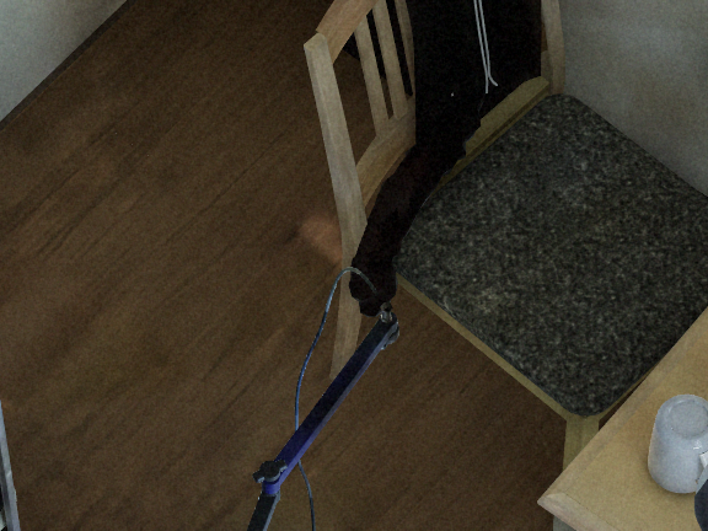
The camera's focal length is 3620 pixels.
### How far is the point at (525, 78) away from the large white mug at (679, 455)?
0.97 metres.

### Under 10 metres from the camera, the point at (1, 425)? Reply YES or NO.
YES.

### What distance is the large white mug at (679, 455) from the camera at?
4.67 metres.

